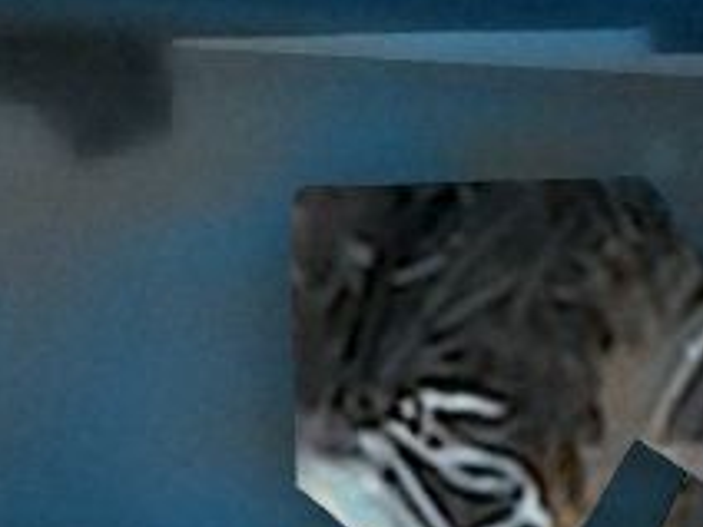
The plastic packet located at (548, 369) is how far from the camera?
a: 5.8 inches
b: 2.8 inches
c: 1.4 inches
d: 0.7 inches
a
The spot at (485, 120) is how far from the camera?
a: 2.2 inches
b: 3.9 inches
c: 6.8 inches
c
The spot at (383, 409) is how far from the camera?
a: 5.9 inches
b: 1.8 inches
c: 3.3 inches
a
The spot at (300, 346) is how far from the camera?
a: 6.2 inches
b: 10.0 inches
a
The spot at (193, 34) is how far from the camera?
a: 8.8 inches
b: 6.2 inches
b
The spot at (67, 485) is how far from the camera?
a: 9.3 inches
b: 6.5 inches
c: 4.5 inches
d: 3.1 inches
b
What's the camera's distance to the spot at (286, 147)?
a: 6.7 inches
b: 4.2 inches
a
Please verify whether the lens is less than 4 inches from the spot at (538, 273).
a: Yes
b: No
b
